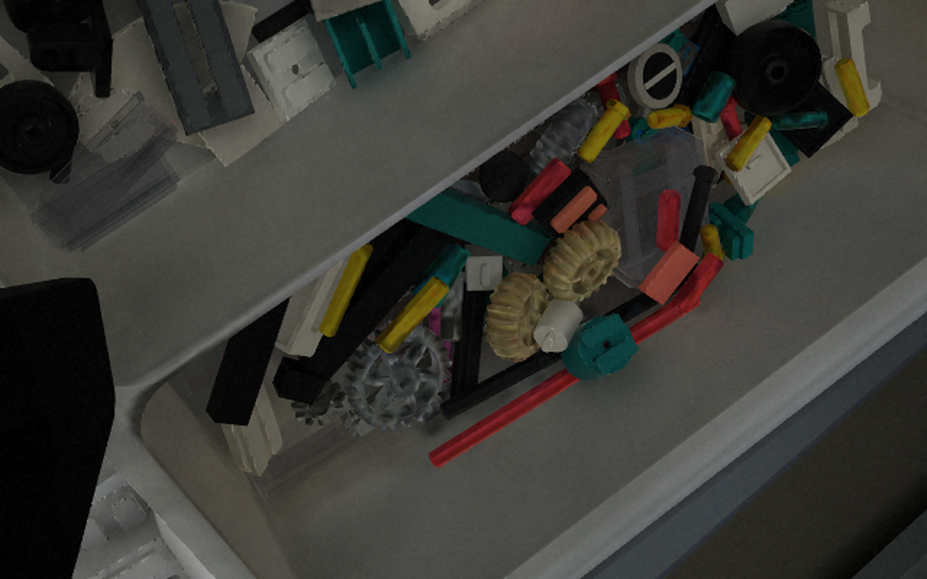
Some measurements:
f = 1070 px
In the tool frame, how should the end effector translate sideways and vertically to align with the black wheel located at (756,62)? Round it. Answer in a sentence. Aligning the claw with the black wheel located at (756,62) in the gripper's frame takes 6 cm right and 2 cm down.
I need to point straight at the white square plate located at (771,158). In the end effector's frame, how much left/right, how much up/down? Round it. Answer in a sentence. Move the gripper 7 cm right and 5 cm down.
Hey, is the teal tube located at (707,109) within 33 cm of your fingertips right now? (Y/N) Y
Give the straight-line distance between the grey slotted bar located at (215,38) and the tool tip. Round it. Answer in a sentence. It measures 15 cm.
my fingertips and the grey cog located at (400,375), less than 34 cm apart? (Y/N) Y
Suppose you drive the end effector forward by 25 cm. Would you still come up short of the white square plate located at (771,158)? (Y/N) N
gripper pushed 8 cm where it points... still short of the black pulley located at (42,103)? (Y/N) Y
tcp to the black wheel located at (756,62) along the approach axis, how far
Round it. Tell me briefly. Around 18 cm forward.
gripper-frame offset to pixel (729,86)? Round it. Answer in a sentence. Measured from the fingertips in the gripper's own frame, pixel (729,86) lies 5 cm right, 3 cm down and 17 cm forward.
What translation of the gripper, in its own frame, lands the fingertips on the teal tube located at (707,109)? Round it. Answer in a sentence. The fingertips will meet the teal tube located at (707,109) after a gripper-frame move of 5 cm right, 3 cm down and 17 cm forward.
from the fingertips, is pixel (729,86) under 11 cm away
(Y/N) N
